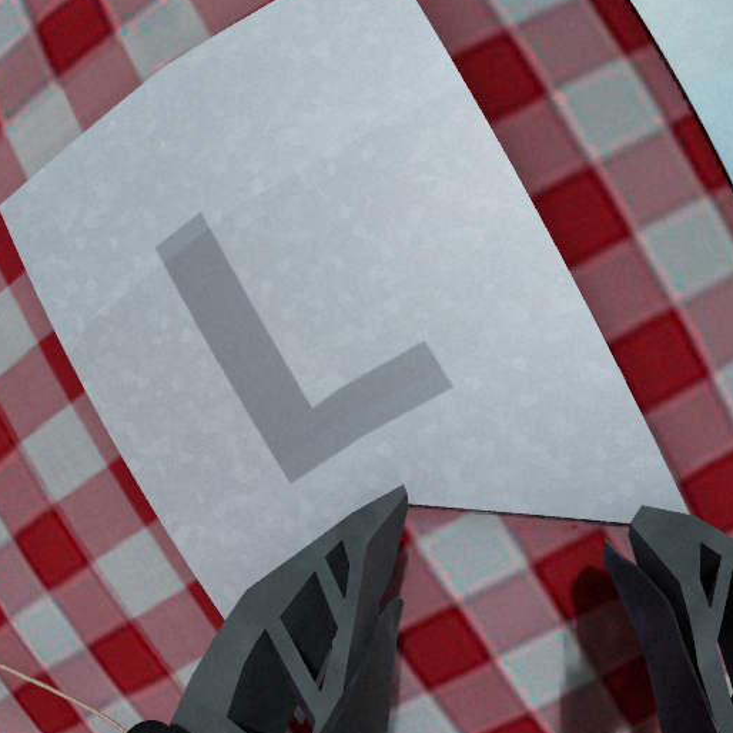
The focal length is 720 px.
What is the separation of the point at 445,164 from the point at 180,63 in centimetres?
7.0

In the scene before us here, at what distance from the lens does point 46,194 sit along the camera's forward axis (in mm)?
171

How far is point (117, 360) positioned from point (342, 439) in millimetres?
60

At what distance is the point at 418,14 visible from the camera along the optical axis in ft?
0.497

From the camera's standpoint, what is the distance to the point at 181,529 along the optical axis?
0.569 feet

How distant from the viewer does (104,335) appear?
0.562ft

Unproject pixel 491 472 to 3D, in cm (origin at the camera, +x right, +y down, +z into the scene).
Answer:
(2.8, 2.4, 15.9)

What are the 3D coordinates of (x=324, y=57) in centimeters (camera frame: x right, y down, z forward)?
(-1.1, -7.1, 15.6)

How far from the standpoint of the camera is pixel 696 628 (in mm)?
87

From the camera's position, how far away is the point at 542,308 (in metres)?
0.154

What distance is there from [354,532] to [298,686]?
0.034 m

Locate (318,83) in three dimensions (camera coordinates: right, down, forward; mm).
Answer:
(-12, -65, 157)

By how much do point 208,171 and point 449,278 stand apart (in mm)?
62

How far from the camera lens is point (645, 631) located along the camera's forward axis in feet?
0.348

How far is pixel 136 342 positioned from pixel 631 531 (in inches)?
4.74

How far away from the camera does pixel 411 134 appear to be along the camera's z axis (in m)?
0.155

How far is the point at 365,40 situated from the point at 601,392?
0.316 feet

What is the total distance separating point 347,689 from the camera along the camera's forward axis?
8.5cm
